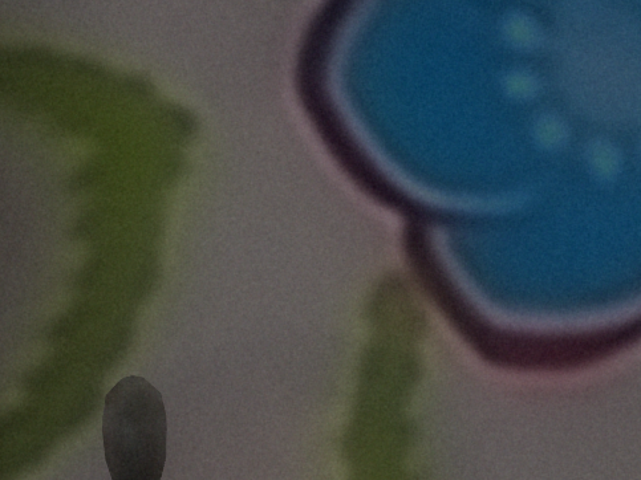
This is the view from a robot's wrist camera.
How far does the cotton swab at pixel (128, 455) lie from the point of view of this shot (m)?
0.087 metres.

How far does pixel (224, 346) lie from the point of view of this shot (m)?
0.186 metres.

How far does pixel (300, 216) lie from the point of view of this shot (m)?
0.189 metres.

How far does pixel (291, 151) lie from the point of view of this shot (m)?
0.190 metres.

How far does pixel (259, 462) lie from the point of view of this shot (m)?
0.185 metres.

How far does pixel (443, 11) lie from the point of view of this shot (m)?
0.194 metres.

